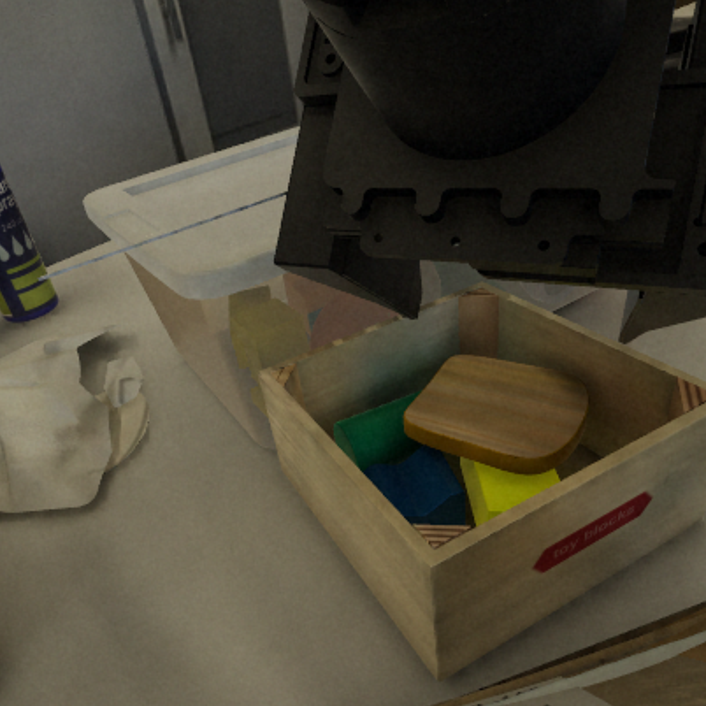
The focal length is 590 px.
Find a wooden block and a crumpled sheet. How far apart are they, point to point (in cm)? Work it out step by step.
Wooden block: pixel (508, 415), depth ≈ 24.4 cm
Crumpled sheet: pixel (23, 455), depth ≈ 31.9 cm
Offset across the image ≈ 23.8 cm
Depth offset = 31.9 − 24.4 = 7.5 cm
Straight-line distance = √(offset across the image² + depth offset²) = √(23.8² + 7.5²) = 25.0 cm
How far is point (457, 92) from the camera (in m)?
0.11
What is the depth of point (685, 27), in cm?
73.5
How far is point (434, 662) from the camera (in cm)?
19.7
